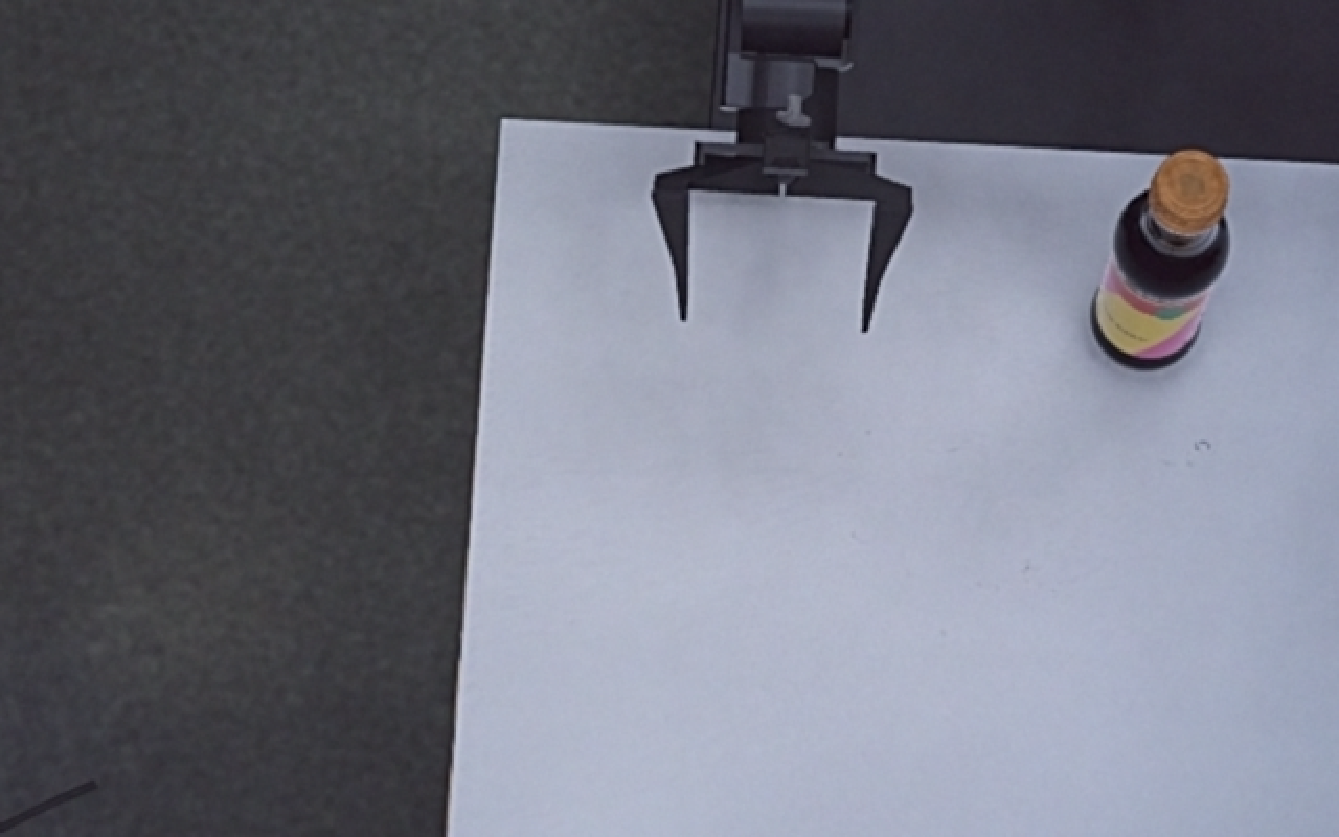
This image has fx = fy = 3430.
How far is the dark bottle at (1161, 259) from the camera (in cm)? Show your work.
Actual size ~ 6.1 cm
Endpoints: (1113, 243), (1217, 278)
Size in pixels = sqrt((1217 - 1113)**2 + (278 - 243)**2) = 110 px
Distance from the camera = focal length * actual size / size in pixels = 3430 * 6.1 / 110 = 190.2 cm
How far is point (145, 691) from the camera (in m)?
2.687
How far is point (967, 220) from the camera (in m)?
2.085
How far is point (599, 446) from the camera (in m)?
2.045
